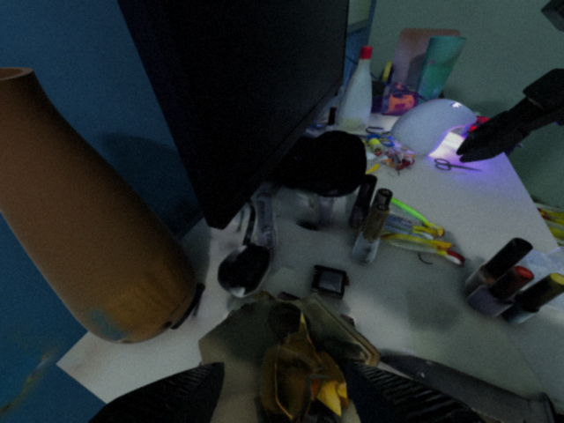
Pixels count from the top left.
Query: Depth order question: does the yellow lure near x=445, y=246 come after the white lamp near x=412, y=129 going away from the camera?
Result: No
Query: Going by depth from the camera, is the surface at x=147, y=310 the nearer one relative to the surface at x=418, y=143?
Result: Yes
Query: For the surface at x=545, y=7 and the surface at x=106, y=255, whose distance to the camera is larger?
Result: The surface at x=545, y=7
Query: what depth is the surface at x=475, y=149 at
Result: 0.428 m
Query: How much more depth does the surface at x=386, y=357 have than the surface at x=205, y=65?
Result: 0.043 m
